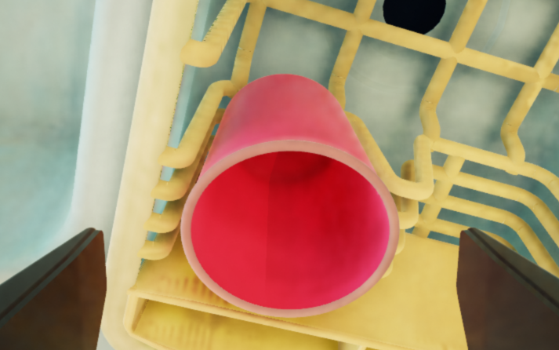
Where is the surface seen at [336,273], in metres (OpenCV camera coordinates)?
(0.013, 0.022, 0.127)

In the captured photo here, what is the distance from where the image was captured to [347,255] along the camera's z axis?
0.128 m

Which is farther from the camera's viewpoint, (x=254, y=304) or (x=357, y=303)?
(x=357, y=303)

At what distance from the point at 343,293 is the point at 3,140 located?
117 mm

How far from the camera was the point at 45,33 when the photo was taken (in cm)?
16.3

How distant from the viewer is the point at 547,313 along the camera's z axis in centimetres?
7.0

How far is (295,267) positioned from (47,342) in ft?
0.218

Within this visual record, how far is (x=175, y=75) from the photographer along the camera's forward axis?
103 mm

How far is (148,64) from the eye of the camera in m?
0.102

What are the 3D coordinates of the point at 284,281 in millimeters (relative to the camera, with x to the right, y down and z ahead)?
(1, 24, 129)

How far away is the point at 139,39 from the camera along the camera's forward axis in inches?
4.14

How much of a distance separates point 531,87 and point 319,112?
75 millimetres

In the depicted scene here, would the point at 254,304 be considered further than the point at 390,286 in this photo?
No

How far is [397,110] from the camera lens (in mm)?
172

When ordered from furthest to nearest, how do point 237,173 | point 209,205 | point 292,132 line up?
point 237,173, point 209,205, point 292,132

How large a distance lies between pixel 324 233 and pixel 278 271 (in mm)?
15

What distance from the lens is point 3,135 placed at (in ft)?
0.574
